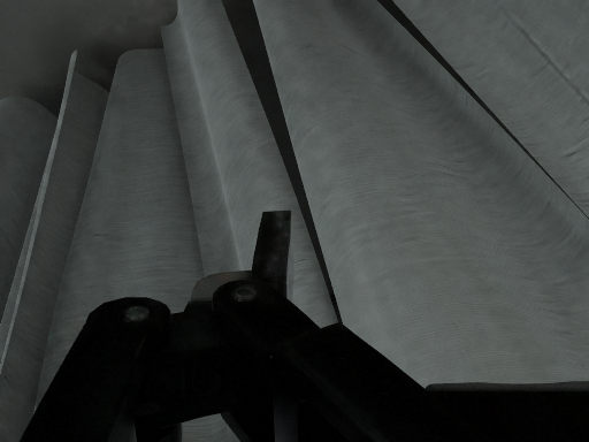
**For this image, determine the depth of the spot at pixel (x=8, y=277). (in inches)**
39.9 inches or so.

**Depth reading at the spot at pixel (x=488, y=366) (inches)?**
About 16.4 inches.

**how far away is the spot at pixel (x=488, y=366) from the spot at pixel (x=8, y=277)
(in inches)**
Roughly 31.8 inches in a straight line.

**What depth does the camera see the spot at pixel (x=125, y=7) at (inches)?**
About 56.8 inches.

**If you measured straight from the spot at pixel (x=252, y=309) to the spot at pixel (x=251, y=105) with a ruler, what would you get (inches)?**
Looks like 29.3 inches.

